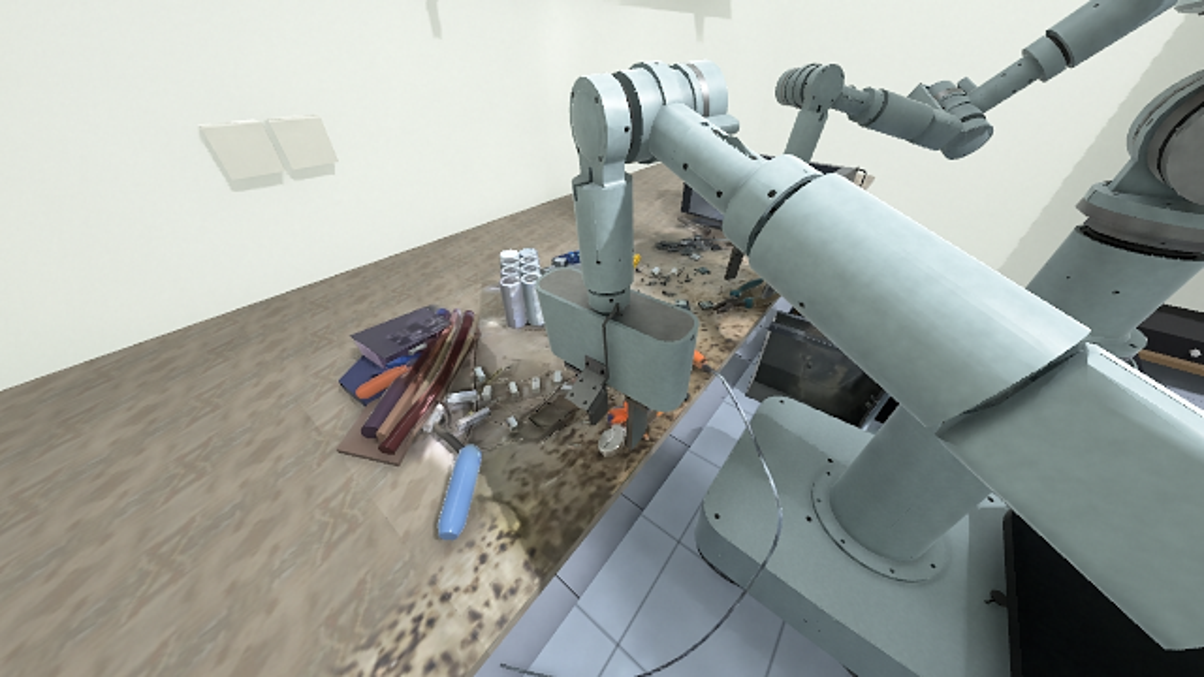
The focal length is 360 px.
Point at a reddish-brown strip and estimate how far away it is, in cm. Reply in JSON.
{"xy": [367, 439], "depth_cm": 45.3}
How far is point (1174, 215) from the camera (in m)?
0.35
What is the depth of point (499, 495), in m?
0.40
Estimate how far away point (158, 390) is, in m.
0.53
